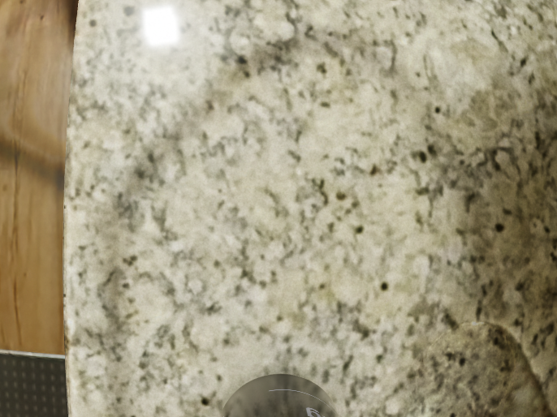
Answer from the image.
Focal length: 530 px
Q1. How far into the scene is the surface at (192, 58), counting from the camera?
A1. 27.6cm

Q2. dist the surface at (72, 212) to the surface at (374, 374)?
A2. 18.8cm

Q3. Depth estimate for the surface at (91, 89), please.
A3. 27.3cm

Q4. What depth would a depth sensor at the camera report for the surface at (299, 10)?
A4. 27.8cm

